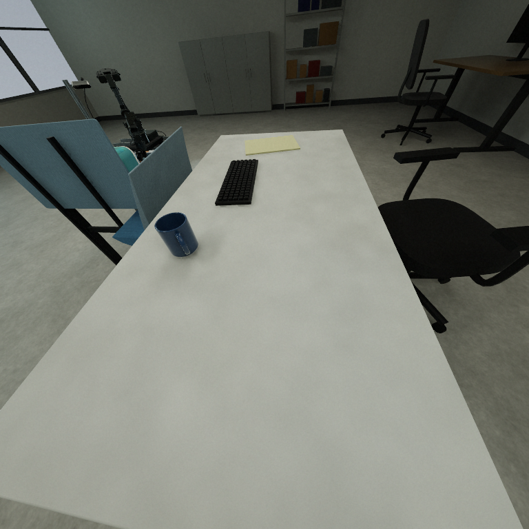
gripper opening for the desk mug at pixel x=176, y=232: 0.076 metres
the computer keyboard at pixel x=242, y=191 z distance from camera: 0.700 metres
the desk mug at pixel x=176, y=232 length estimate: 0.125 metres
